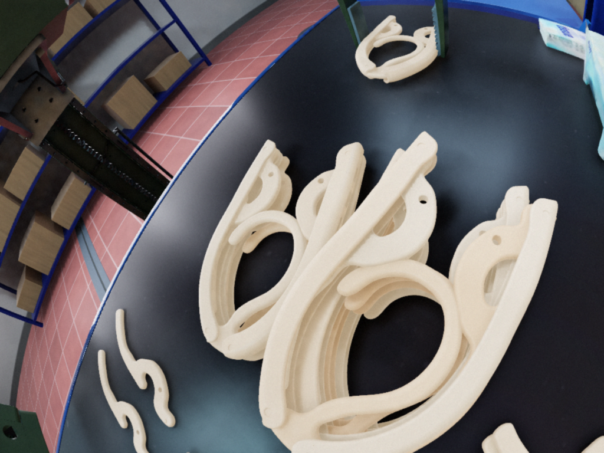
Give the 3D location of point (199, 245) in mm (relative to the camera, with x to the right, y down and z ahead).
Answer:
(-73, 13, 178)

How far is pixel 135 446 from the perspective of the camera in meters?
0.12

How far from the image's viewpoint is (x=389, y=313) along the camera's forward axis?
112mm

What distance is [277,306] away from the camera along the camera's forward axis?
0.11 meters

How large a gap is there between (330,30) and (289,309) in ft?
1.10

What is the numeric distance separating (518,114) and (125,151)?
0.75 metres

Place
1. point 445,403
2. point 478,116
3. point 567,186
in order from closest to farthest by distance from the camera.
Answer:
point 445,403 < point 567,186 < point 478,116

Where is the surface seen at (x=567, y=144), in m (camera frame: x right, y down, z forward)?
(0.174, -0.054, 0.103)

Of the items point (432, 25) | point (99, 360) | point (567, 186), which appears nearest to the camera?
point (567, 186)

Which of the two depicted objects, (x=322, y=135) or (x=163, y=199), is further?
(x=163, y=199)

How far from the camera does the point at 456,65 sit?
0.548 ft

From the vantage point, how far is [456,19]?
0.661ft

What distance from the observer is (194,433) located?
0.11 metres

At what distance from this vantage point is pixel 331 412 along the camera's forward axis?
2.72 inches

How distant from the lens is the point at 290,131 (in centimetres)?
19.6

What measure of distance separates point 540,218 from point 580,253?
64 mm

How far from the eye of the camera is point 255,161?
0.533ft

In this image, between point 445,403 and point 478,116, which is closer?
point 445,403

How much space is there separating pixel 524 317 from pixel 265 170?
0.533ft

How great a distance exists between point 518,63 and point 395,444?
0.28 m

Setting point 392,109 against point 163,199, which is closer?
point 392,109

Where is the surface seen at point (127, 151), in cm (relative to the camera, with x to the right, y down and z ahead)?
(-45.0, -19.4, 55.5)

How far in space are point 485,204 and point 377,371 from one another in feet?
0.33
